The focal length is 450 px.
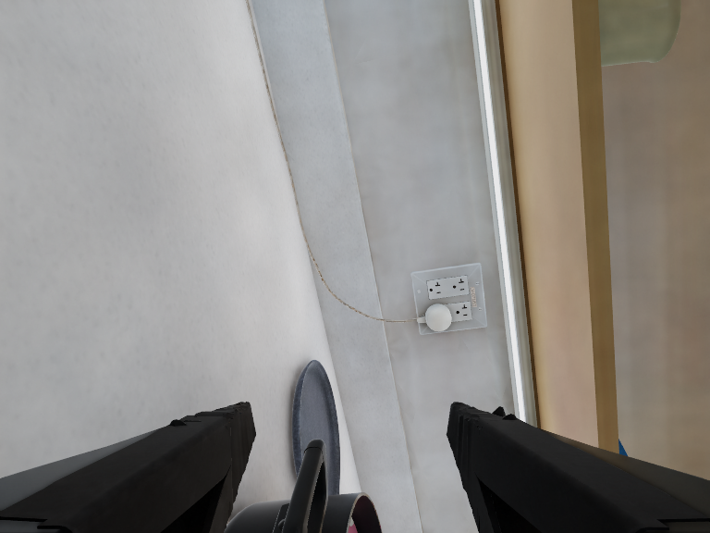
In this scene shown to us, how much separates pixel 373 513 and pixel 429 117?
539mm

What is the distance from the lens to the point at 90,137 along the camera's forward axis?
0.899 ft

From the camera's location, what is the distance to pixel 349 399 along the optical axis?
2.729 feet

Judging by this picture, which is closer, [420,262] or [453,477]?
[420,262]

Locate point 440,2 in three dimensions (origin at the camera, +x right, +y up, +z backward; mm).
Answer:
(122, 378, -650)

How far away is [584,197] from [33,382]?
40.5cm

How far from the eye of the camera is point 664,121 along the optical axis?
63.9 cm

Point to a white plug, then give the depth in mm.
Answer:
[436, 323], 749 mm

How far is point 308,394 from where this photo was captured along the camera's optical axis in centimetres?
62.1

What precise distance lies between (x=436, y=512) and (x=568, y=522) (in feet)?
3.157

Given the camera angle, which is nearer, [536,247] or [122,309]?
[122,309]

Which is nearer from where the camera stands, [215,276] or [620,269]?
[215,276]

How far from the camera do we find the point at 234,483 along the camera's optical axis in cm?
10.5

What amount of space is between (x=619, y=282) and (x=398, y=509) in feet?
1.916

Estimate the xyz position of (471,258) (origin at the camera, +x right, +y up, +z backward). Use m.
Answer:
(0.193, 0.013, -0.748)

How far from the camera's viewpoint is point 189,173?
39.3 centimetres

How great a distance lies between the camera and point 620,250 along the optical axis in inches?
27.31

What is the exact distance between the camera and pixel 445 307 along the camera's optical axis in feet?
2.488
